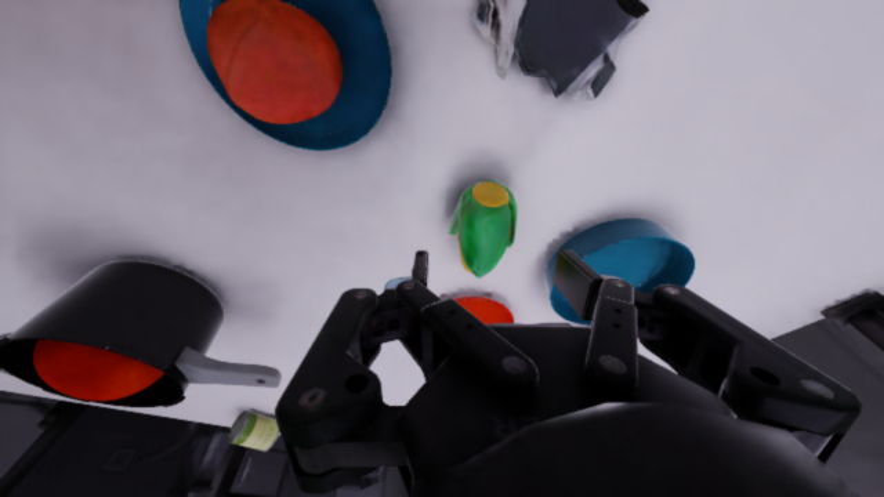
Please state the horizontal and vertical adjustment that aligns the gripper's axis with the black pot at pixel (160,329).
24.4 centimeters to the left, 7.2 centimeters down
how much to nudge the hand left or right for the spot at pixel (641,278)
16.4 centimeters to the right
how much to nudge the hand left or right for the spot at pixel (287,159)
13.1 centimeters to the left
In this image, how far are the gripper's fingertips from the spot at pixel (839,245)?
33.4 centimeters
